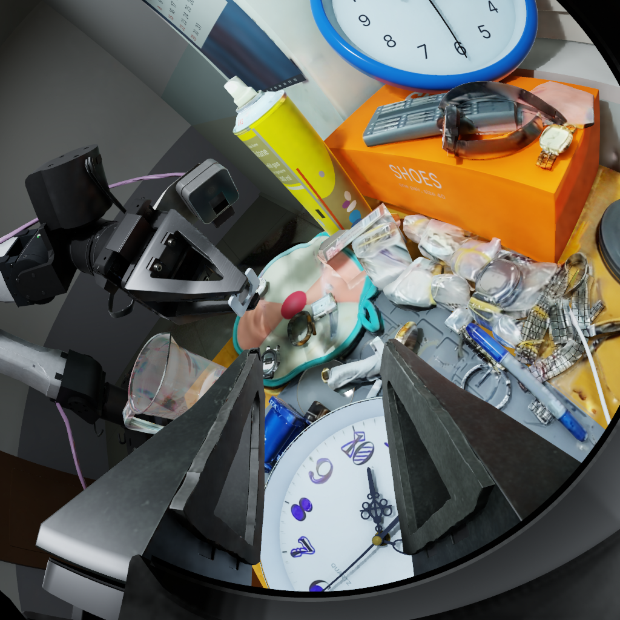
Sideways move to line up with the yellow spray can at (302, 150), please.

0.5 centimeters to the left

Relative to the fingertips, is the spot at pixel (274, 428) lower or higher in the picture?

lower

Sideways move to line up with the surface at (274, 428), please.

3.7 centimeters to the left

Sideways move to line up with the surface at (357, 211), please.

5.8 centimeters to the right

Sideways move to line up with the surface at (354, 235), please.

4.8 centimeters to the right

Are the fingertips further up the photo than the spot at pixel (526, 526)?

yes

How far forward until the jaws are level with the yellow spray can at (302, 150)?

around 23.8 centimeters

